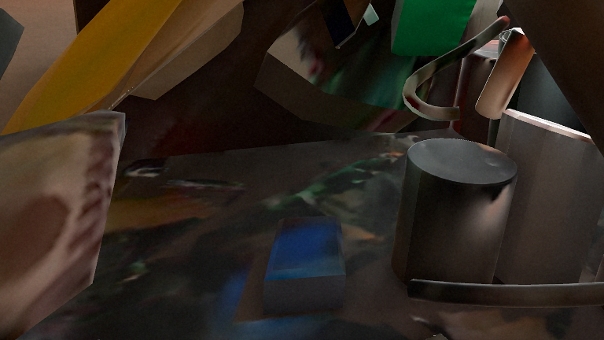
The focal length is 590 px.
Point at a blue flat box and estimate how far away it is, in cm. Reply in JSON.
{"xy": [311, 246], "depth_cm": 27.0}
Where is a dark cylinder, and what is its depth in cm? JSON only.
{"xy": [445, 207], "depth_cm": 25.2}
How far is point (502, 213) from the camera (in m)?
0.26
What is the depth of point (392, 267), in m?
0.29
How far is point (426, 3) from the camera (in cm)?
34.2
